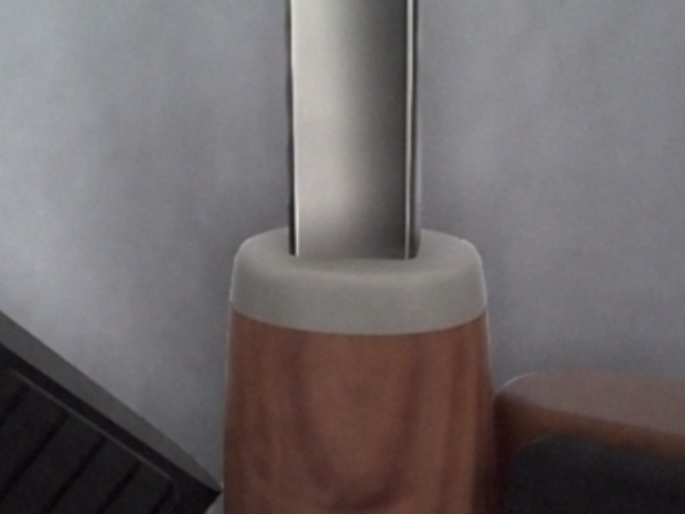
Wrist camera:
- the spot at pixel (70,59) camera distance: 11.2 cm
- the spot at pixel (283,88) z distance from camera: 11.3 cm
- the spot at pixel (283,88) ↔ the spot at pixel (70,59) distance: 2.1 cm
